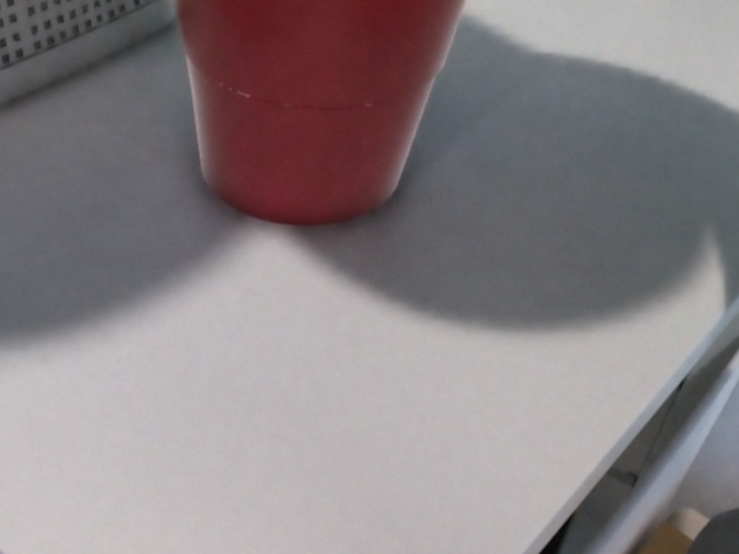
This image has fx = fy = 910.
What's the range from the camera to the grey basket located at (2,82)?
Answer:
270 mm or so.
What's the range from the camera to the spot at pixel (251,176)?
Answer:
234 mm or so.
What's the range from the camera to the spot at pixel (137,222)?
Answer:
239 mm or so.
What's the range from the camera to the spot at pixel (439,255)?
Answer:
241 mm or so.
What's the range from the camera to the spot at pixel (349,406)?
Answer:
200 mm or so.
